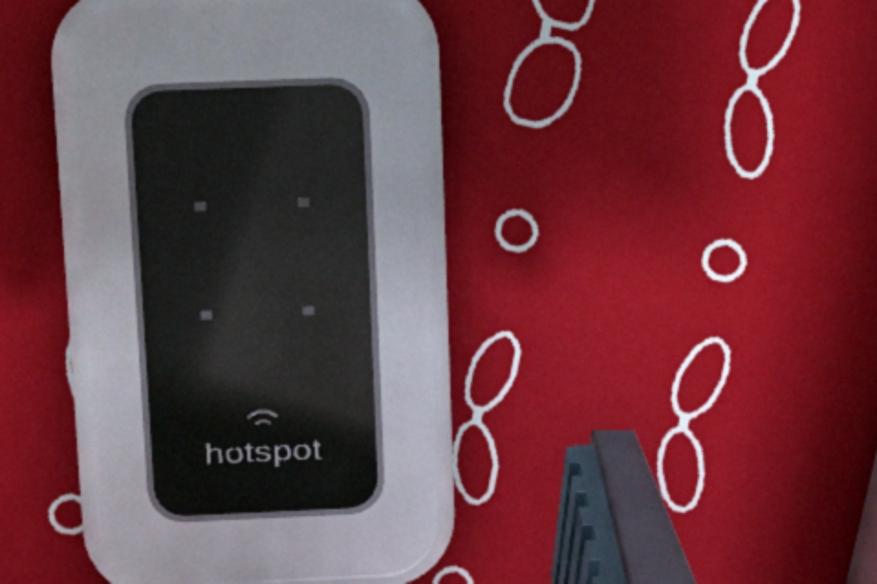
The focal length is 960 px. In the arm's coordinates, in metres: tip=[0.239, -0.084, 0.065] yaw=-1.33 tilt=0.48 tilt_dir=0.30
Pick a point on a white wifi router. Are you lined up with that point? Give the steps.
White wifi router: pixel (222, 464)
Going straight down, the gripper lands at: (287, 410)
Gap right in the image: about -0.010 m
Gap up in the image: about -0.008 m
Image right, in the arm's axes = (cos(yaw), sin(yaw)) = (cos(-1.33), sin(-1.33)) = (0.238, -0.971)
Image up, in the arm's axes = (-sin(yaw), cos(yaw)) = (0.971, 0.238)
Move = gap right * image right + gap up * image up = -0.010 * (0.238, -0.971) + (-0.008) * (0.971, 0.238) = (-0.010, 0.008) m
Goal = tip + move = (0.239, -0.084) + (-0.010, 0.008) = (0.229, -0.076) m
Length of the move = sqrt((-0.010)^2 + 0.008^2) = 0.013 m
Lined up (within 0.02 m)? 0.013 < 0.02, so yes
